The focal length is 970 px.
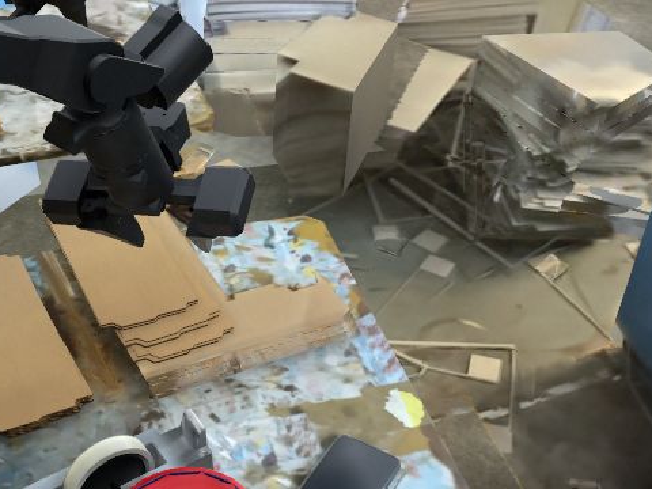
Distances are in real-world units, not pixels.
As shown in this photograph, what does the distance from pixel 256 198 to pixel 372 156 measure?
0.427 meters

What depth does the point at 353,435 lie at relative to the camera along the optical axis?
107.0cm

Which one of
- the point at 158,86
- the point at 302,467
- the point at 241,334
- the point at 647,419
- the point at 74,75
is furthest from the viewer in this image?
the point at 647,419

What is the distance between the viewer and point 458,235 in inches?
103.08

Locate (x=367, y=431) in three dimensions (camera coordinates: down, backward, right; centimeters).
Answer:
(20.7, -107.6, 4.6)

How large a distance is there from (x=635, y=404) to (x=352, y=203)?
3.089 feet

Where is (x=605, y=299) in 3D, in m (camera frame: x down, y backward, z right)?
(0.137, -2.444, 0.695)

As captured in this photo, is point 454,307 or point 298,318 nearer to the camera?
point 298,318

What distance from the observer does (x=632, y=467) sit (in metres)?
2.004

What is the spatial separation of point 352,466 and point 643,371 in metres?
1.400

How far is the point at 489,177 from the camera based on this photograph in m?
2.870

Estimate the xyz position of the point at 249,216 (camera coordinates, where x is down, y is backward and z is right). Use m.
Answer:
(-0.075, -2.616, -0.208)

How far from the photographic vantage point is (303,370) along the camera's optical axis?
114.6cm

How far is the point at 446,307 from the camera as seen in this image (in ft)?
7.776

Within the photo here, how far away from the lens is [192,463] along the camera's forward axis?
3.059 ft

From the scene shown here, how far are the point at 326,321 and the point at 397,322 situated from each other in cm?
115.8

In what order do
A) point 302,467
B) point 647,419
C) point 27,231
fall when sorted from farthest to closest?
1. point 27,231
2. point 647,419
3. point 302,467

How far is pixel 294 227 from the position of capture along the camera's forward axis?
1.377 metres

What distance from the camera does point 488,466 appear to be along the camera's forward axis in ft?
6.478

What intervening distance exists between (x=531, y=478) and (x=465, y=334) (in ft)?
1.416

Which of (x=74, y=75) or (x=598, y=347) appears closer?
(x=74, y=75)

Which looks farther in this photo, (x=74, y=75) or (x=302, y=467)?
(x=302, y=467)

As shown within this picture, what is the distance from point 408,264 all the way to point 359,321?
1286 mm
